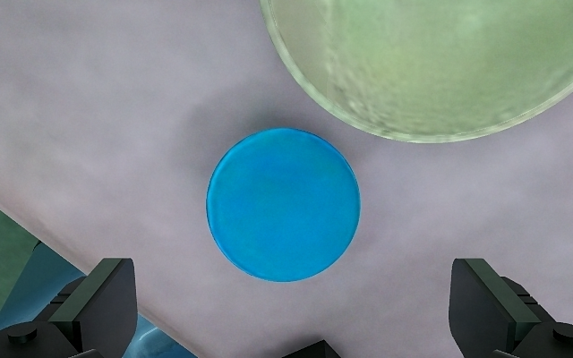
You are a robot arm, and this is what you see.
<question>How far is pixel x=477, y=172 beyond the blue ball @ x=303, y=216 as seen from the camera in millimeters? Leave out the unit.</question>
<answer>64</answer>
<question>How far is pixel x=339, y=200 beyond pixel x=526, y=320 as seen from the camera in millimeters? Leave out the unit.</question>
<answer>96</answer>
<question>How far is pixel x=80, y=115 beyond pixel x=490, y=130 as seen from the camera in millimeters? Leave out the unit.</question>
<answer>56</answer>
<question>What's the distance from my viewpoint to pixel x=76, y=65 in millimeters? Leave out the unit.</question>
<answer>226</answer>
